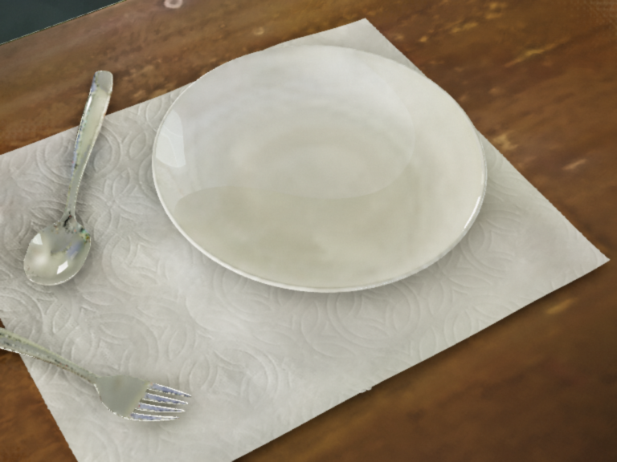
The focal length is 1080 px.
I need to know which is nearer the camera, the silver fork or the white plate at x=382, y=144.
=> the silver fork
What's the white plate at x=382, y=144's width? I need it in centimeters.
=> 22.0 cm
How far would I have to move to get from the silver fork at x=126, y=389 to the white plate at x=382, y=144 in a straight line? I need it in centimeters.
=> 25.2 cm
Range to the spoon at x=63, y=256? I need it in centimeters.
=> 68.8 cm
